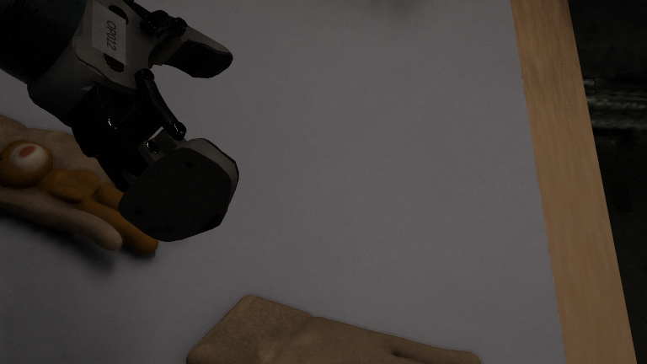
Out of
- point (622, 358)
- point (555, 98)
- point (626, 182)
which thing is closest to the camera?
point (622, 358)

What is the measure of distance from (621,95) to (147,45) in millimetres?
1584

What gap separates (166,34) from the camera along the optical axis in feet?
3.665

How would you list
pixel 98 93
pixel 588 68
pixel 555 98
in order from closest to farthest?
pixel 98 93, pixel 555 98, pixel 588 68

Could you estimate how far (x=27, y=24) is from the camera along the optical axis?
3.397 ft

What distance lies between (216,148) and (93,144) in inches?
2.35

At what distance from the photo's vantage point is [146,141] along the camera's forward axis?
41.26 inches

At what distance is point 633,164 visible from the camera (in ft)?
8.424

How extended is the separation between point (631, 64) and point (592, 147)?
125.2 centimetres

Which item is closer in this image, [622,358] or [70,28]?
[70,28]

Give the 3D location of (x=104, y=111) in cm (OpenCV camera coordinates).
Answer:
(-10.6, -3.4, 103.9)

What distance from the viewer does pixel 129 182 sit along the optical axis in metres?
1.052

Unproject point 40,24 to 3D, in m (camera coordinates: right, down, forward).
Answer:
(-0.137, -0.076, 1.038)

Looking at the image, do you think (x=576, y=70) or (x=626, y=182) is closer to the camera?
(x=576, y=70)

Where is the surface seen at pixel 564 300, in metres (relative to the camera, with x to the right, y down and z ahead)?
(0.154, 0.076, 1.380)

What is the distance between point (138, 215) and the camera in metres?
1.063

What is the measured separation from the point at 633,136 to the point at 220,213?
5.301 ft

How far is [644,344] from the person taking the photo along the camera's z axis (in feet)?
7.539

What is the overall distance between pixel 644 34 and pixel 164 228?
1823 millimetres

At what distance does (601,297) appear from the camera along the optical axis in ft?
4.538

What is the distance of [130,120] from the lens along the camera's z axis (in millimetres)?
1058

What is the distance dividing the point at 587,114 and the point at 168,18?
52.4 cm

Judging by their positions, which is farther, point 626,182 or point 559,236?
point 626,182
